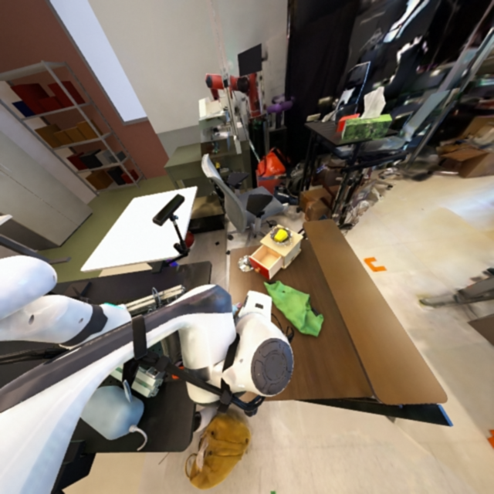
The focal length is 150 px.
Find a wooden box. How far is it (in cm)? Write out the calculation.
Pixel: (274, 254)
Edge pixels: (262, 238), (289, 263)
Apparent span = √((289 - 262)² + (263 - 238)²) = 37 px
Real span ≈ 18.3 cm
Distance from the camera = focal length · real span / apparent span = 150 · 18.3 / 37 = 74.2 cm
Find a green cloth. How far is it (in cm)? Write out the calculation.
Pixel: (310, 321)
Edge pixels: (284, 314), (306, 294)
Apparent span = √((306 - 284)² + (314 - 294)²) = 30 px
Real span ≈ 12.4 cm
Distance from the camera = focal length · real span / apparent span = 150 · 12.4 / 30 = 62.0 cm
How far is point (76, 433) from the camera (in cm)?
43.9
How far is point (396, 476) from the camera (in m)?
0.719
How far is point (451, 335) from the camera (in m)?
1.008
